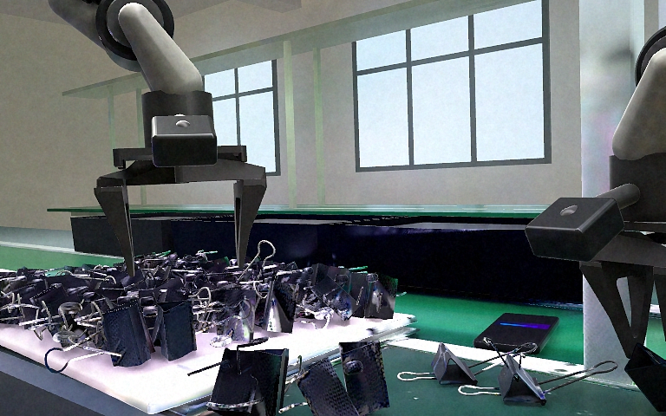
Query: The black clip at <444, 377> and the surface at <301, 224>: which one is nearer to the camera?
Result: The black clip at <444, 377> sits closer.
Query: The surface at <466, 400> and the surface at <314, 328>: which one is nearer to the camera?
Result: The surface at <466, 400> sits closer.
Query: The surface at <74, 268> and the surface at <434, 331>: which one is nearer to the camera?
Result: The surface at <434, 331> sits closer.
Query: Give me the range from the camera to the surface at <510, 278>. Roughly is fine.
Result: Around 85 centimeters.
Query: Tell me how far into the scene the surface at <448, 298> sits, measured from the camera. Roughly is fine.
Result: Estimated at 90 centimeters.
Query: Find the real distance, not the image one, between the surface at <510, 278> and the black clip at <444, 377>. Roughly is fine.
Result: roughly 37 centimeters
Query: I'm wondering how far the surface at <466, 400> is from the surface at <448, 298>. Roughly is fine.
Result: Roughly 43 centimeters.
